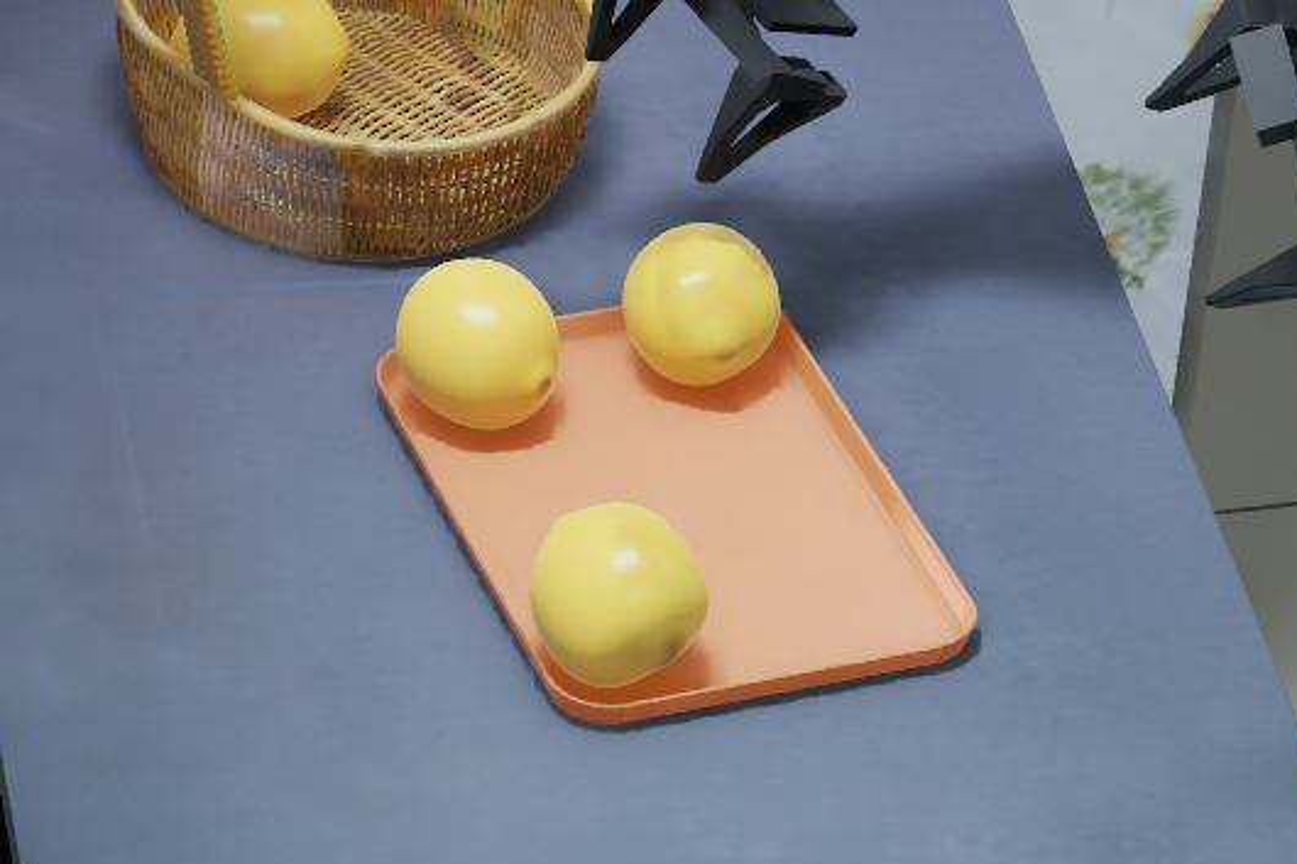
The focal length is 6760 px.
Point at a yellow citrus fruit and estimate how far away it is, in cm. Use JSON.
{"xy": [463, 334], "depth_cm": 323.8}
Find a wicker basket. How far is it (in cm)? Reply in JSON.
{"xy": [182, 130], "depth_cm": 338.9}
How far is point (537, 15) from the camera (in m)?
3.513
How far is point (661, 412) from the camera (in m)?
3.310
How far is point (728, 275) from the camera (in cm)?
328.7
